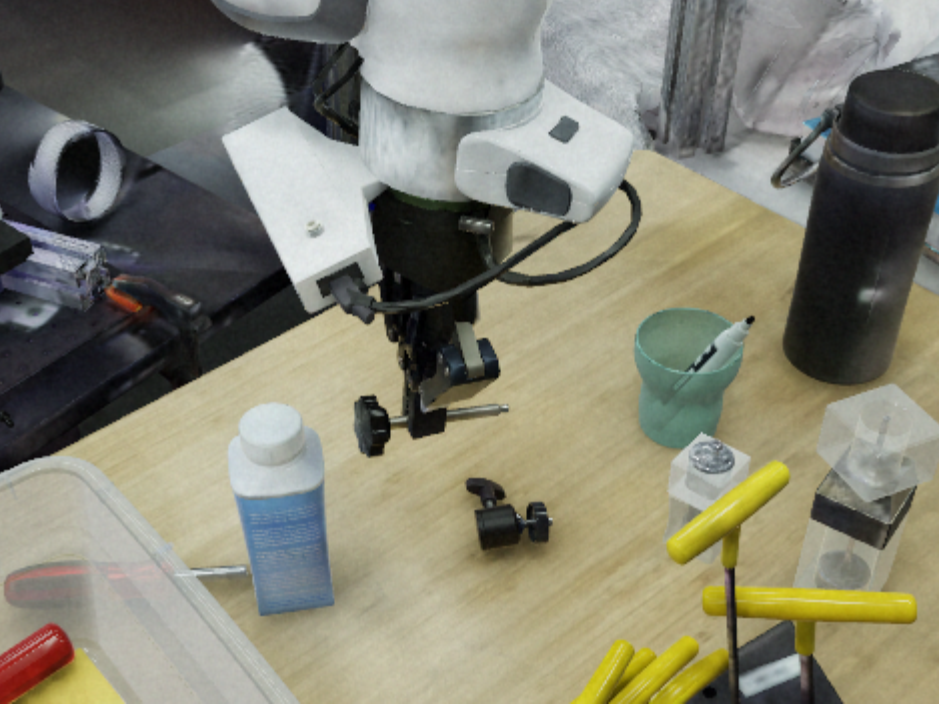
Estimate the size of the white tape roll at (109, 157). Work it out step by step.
Physical span ≈ 9.3 cm
Edge pixels: (55, 215), (98, 128)
Span in the image = sqrt((98 - 55)^2 + (215 - 128)^2) = 97 px
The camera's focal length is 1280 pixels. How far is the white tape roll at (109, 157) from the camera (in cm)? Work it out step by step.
Distance from the camera = focal length * physical span / span in the image = 1280 * 9.3 / 97 = 122.7 cm
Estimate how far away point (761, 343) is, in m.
1.033
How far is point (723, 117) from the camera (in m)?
1.320
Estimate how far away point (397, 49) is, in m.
0.572
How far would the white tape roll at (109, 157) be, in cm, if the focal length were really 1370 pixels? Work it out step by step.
Distance from the camera = focal length * physical span / span in the image = 1370 * 9.3 / 97 = 131.4 cm
